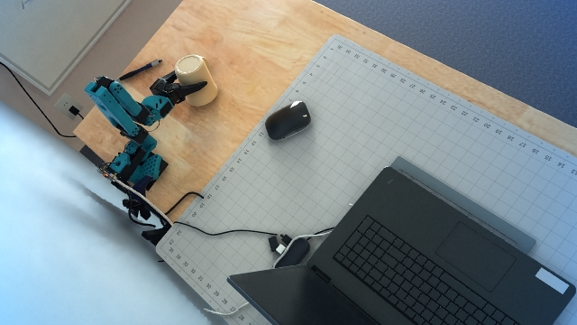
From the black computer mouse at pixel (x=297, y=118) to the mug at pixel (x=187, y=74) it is 0.9 feet.
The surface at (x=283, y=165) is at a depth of 4.1 feet.
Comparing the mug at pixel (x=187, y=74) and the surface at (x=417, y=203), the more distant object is the mug at pixel (x=187, y=74).
